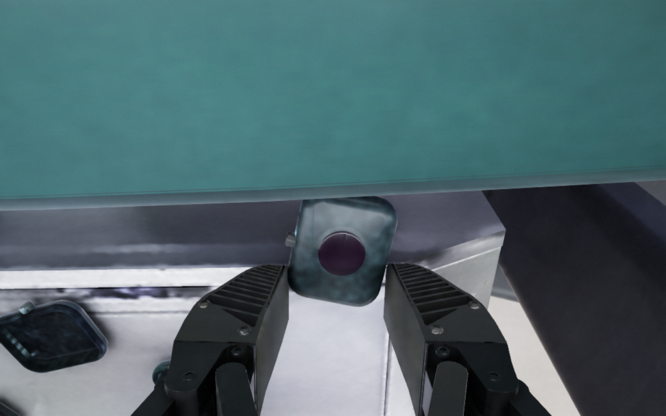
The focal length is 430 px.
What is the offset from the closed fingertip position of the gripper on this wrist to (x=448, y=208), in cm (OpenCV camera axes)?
(6.3, -3.2, 6.2)

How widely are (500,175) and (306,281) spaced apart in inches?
3.19

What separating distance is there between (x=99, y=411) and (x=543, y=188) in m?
0.526

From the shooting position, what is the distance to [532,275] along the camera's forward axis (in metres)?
0.533

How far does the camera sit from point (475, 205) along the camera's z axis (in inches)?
9.69

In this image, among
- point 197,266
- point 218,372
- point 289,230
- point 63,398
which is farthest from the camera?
point 63,398

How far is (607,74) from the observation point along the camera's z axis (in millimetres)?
121

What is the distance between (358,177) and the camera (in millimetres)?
137

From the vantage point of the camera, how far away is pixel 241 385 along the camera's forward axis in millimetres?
99

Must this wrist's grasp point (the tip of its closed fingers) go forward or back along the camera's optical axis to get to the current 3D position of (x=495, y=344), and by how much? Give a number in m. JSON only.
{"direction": "back", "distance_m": 0.065}

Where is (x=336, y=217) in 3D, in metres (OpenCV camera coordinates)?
(0.001, 0.004, 0.163)

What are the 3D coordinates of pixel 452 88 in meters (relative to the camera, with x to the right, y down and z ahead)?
(0.034, -0.034, 0.123)

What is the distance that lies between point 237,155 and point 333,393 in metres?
0.169

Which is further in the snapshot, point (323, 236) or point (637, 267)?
point (637, 267)

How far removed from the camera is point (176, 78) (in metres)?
0.121

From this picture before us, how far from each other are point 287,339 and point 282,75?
148 millimetres

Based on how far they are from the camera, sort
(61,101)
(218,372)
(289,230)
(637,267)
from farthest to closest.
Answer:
(637,267), (289,230), (61,101), (218,372)

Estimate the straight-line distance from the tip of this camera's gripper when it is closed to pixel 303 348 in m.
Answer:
0.065

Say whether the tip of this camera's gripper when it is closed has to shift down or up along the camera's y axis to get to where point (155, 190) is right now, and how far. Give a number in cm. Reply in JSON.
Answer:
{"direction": "up", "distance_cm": 3.8}

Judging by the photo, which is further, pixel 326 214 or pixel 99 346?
pixel 99 346

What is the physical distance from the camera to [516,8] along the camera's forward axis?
11.2cm

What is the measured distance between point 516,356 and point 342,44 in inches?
52.86

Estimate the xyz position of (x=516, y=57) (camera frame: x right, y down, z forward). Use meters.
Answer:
(0.050, -0.041, 0.119)

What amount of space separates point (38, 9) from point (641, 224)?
1.633 feet

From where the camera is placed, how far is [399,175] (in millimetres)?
137

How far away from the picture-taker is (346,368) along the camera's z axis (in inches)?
9.29
